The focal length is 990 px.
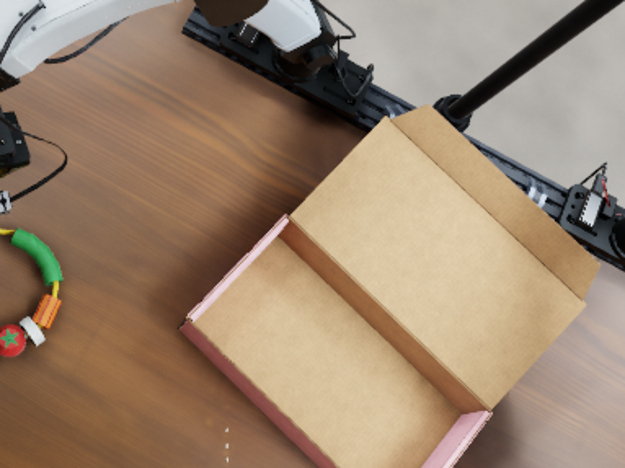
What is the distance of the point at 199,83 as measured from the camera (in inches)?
49.60

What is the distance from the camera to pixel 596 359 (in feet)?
4.30

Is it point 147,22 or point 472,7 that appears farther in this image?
point 472,7

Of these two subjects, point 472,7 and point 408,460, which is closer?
point 408,460

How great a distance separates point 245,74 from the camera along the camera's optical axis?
1.28 metres

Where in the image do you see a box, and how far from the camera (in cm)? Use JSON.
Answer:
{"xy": [382, 359], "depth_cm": 122.8}

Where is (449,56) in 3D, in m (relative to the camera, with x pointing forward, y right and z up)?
(2.278, 0.316, 0.411)

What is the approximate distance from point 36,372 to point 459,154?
543mm

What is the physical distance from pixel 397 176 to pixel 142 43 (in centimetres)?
37.3

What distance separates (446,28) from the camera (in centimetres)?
229.6

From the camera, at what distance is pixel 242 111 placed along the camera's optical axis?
126.6cm

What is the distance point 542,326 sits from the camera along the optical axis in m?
1.18

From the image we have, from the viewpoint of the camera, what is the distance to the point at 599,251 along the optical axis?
132.3 centimetres

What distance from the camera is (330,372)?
3.956 ft

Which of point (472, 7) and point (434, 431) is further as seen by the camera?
point (472, 7)

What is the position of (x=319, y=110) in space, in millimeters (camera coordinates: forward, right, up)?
(1296, 8, 163)

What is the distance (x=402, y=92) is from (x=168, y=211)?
1120 mm

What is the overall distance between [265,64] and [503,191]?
339 mm
